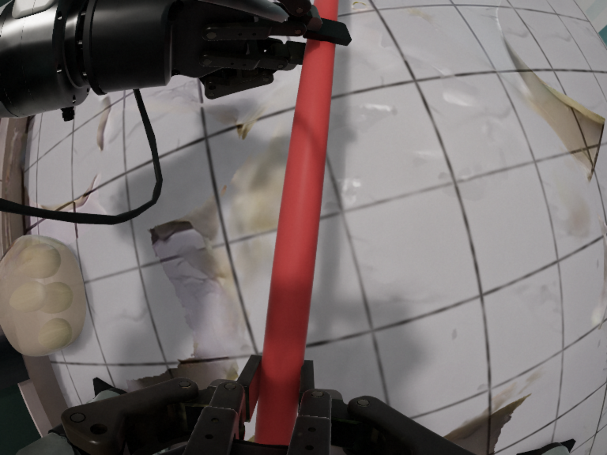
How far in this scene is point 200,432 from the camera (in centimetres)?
6.3

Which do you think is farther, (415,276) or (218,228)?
(218,228)

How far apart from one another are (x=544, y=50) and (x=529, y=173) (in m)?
0.272

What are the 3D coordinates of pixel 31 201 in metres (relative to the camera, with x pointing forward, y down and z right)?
(0.415, -0.058, -0.612)

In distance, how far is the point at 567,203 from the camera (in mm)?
288

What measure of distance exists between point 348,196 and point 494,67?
12.60 inches

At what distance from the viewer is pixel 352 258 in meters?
0.326

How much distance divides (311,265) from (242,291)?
8.77 inches

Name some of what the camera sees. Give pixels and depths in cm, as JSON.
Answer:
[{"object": "red broom", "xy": [292, 208], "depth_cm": 14.6}]

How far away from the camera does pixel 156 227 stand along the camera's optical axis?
362mm

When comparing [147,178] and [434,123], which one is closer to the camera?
[434,123]

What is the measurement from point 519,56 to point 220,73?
471mm

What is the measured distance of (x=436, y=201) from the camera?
317 mm

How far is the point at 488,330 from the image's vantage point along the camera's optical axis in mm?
297

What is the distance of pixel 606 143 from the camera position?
0.275 m

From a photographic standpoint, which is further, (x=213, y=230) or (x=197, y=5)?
(x=213, y=230)

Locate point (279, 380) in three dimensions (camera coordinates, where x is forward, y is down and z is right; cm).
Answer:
(12.7, 7.7, -1.2)

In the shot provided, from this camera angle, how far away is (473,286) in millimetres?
305
